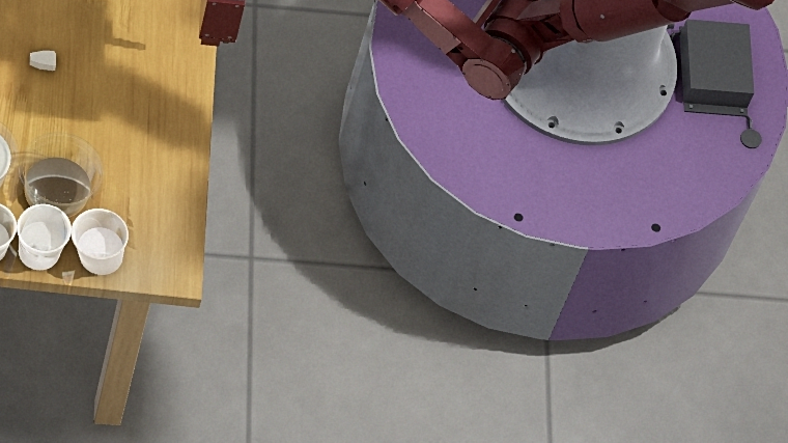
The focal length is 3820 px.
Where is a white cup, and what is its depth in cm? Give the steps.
Location: (36, 247)
Endpoints: (44, 204), (44, 269)
Apparent span = 269 - 204 = 65 px
Actual span ~ 7.7 cm
Distance from the camera = focal length * actual span / apparent span = 3820 * 7.7 / 65 = 452.5 cm
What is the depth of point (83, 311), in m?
5.033
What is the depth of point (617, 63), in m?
4.833
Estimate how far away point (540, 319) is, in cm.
500.6
